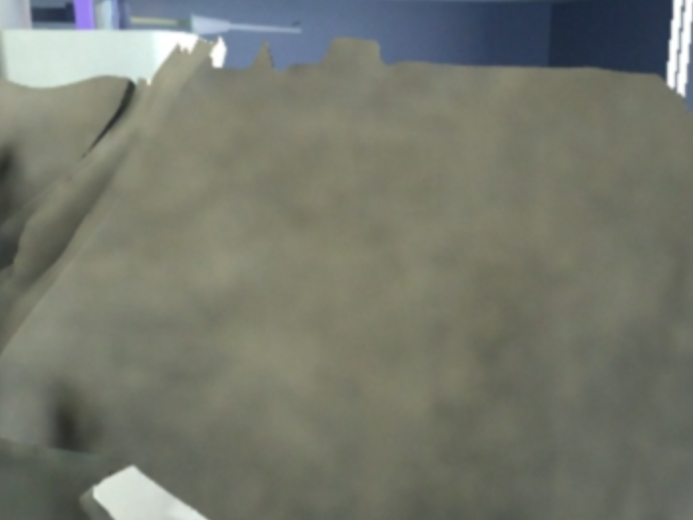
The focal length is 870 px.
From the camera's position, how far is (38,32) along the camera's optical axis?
985 mm

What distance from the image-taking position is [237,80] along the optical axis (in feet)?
0.61

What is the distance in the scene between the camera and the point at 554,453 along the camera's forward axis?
118 mm

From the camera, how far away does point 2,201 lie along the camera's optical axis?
31.1cm

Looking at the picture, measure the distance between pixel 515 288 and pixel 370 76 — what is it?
0.05m

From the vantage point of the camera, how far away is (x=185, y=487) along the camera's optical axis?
0.522 feet

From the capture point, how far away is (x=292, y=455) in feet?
0.49

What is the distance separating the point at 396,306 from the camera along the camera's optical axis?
141 millimetres

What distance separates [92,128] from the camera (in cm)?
30.3

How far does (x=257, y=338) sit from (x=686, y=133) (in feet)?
0.27

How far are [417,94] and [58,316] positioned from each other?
0.09 metres

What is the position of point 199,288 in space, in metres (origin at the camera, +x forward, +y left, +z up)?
(0.169, 0.028, -0.006)

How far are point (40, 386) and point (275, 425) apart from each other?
5.4cm

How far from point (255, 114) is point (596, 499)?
10.1cm

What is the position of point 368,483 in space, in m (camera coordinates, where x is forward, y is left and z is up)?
(0.137, -0.004, -0.036)

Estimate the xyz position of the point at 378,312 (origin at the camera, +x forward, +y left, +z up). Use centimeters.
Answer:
(14.3, -0.5, -0.9)

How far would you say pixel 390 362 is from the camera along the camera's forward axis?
14.0 cm

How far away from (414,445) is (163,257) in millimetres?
70
